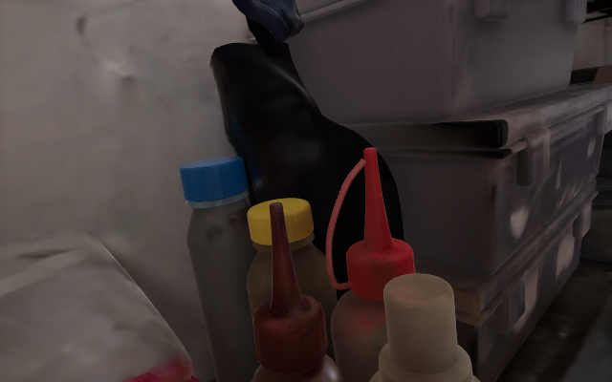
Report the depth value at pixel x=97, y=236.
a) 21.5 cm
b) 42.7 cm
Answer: a
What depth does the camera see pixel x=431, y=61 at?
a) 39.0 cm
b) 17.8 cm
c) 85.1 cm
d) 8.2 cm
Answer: b
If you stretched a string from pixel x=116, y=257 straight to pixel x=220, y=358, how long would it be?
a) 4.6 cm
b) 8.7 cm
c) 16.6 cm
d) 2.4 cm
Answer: b
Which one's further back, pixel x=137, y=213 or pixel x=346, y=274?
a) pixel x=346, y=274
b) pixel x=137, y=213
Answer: b
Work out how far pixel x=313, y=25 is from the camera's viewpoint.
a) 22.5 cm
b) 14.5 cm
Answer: a
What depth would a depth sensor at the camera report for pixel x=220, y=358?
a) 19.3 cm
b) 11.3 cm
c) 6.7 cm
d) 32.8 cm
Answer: a
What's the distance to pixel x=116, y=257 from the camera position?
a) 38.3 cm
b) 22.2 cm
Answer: b
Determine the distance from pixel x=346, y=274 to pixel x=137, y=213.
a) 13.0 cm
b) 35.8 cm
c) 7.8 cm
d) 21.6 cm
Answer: a
